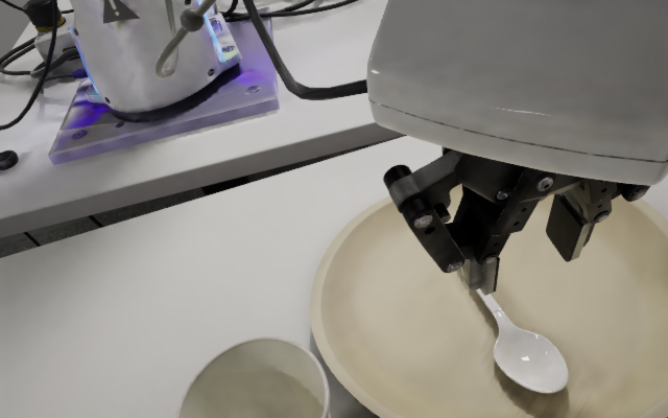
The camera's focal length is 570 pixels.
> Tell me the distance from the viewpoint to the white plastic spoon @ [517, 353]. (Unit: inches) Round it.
From where the picture was taken, the white plastic spoon @ [517, 353] is about 14 in away.
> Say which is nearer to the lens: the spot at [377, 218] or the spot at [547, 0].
Between the spot at [377, 218] and the spot at [547, 0], the lens is nearest to the spot at [547, 0].
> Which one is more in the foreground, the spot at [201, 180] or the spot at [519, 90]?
Comparing the spot at [201, 180] and the spot at [519, 90], the smaller distance from the camera belongs to the spot at [519, 90].
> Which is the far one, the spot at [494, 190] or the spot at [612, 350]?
Comparing the spot at [612, 350] and the spot at [494, 190], the more distant object is the spot at [612, 350].
